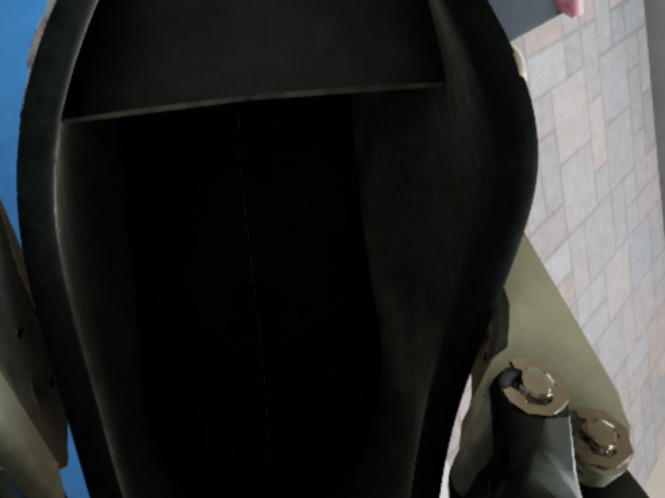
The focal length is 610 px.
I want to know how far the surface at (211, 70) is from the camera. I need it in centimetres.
8.8 centimetres.
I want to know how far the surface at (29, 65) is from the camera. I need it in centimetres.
7.8 centimetres.
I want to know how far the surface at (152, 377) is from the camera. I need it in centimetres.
15.2 centimetres.
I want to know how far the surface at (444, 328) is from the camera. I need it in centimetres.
10.9 centimetres.
